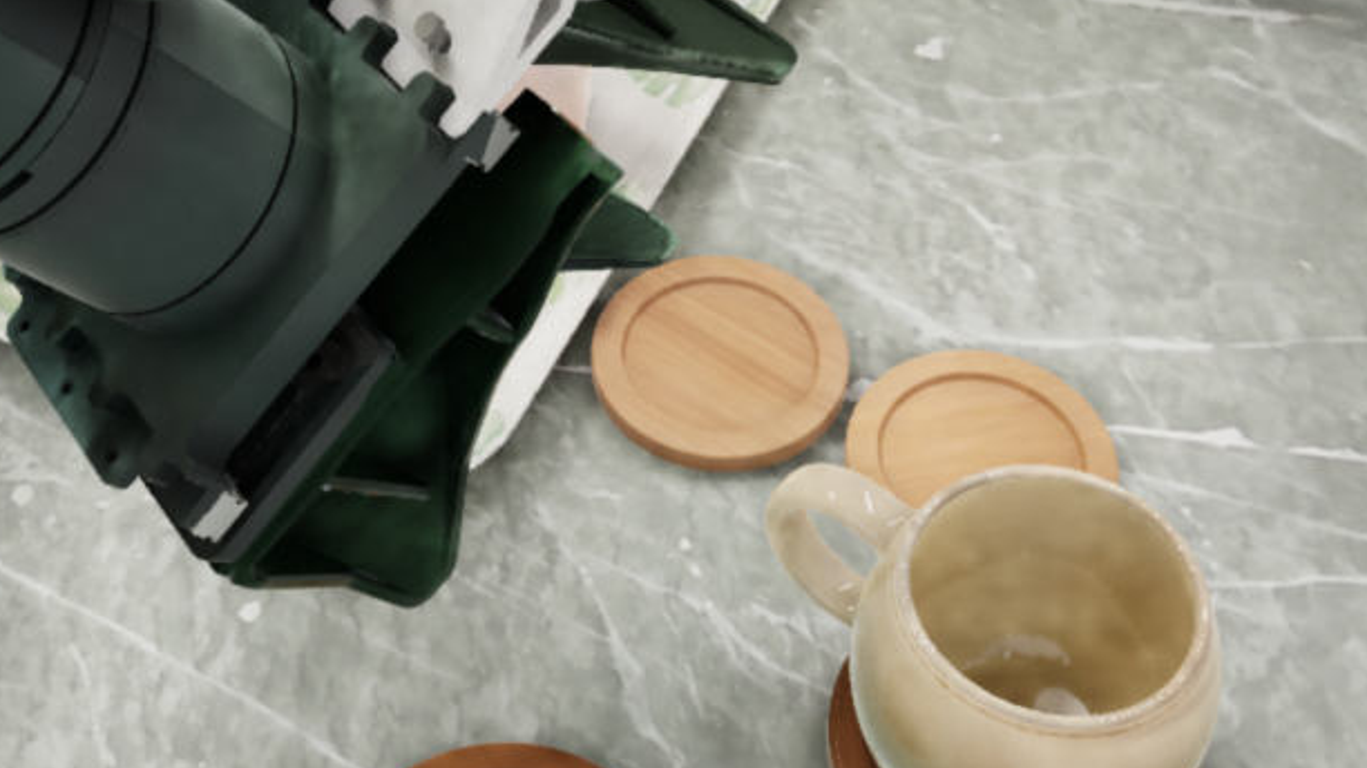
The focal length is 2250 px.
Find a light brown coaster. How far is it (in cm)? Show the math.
Position in the image: (718, 327)
Endpoints: (591, 363), (848, 363)
Apparent size = 848 - 591 = 257 px
Real size ≈ 9.0 cm
Depth = focal length · real size / apparent size = 2250 · 9.0 / 257 = 78.8 cm
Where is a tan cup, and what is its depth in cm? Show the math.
Position in the image: (1077, 742)
Endpoints: (855, 705), (1188, 545)
Apparent size = √((1188 - 855)² + (705 - 545)²) = 369 px
Real size ≈ 10.4 cm
Depth = focal length · real size / apparent size = 2250 · 10.4 / 369 = 63.4 cm
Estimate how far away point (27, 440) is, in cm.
79.3
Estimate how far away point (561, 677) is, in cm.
72.0
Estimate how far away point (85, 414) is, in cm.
40.4
